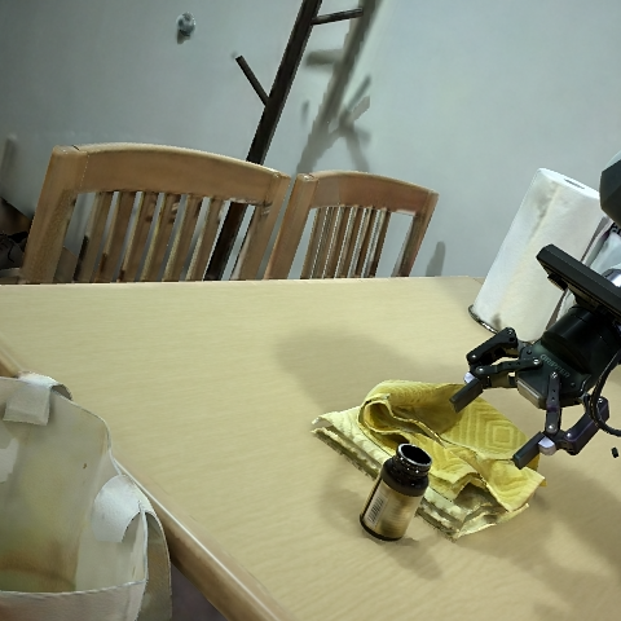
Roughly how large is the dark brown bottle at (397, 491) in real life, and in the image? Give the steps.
Real size ≈ 9.3 cm
Edge pixels: (375, 537), (419, 447)
Size in the image = √((419 - 375)² + (537 - 447)²) = 100 px
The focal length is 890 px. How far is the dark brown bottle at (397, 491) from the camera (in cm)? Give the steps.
Depth = focal length × real size / size in the image = 890 × 9.3 / 100 = 82.8 cm
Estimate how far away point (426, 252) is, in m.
2.125
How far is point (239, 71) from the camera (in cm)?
239.9
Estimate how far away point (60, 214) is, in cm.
121.3
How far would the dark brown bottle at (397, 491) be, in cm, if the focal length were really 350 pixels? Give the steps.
Depth = focal length × real size / size in the image = 350 × 9.3 / 100 = 32.6 cm
